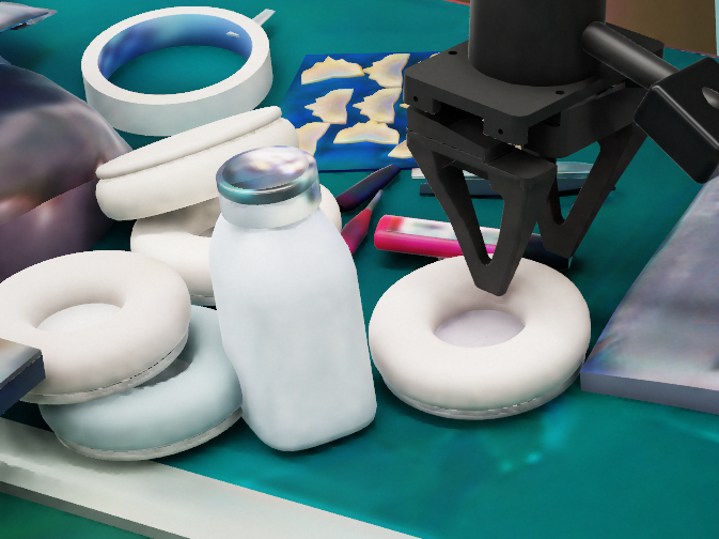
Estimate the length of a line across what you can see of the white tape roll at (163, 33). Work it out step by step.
Actual size ≈ 9.3 cm
Edge pixels: (82, 71), (272, 71)
Size in pixels = 272 - 82 = 190 px
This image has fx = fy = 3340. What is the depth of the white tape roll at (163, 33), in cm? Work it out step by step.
Distance = focal length × actual size / size in pixels = 3340 × 9.3 / 190 = 163.5 cm
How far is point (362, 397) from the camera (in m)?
1.387
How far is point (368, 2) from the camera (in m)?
1.694
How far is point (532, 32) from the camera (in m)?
1.364
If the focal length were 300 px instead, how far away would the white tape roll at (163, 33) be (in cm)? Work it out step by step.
Distance = focal length × actual size / size in pixels = 300 × 9.3 / 190 = 14.7 cm
